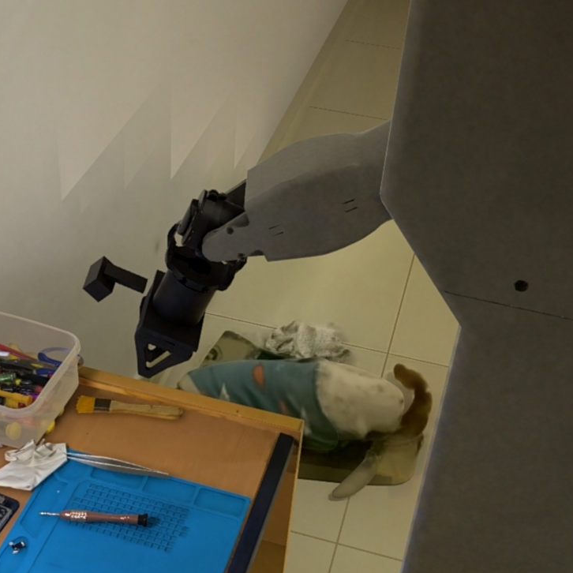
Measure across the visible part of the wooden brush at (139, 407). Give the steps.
True span: about 12.6 cm
Opposite edges: (77, 403), (182, 411)
Apparent span = sqrt((182 - 77)^2 + (411 - 403)^2) = 105 px
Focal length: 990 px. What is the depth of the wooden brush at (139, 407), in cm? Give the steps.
Distance from the camera = focal length * true span / apparent span = 990 * 12.6 / 105 = 118.8 cm
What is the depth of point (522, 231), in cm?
52.9
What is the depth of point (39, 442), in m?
1.145
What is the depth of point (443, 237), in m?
0.547
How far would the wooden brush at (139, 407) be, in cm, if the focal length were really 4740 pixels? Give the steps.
Distance from the camera = focal length * true span / apparent span = 4740 * 12.6 / 105 = 568.8 cm
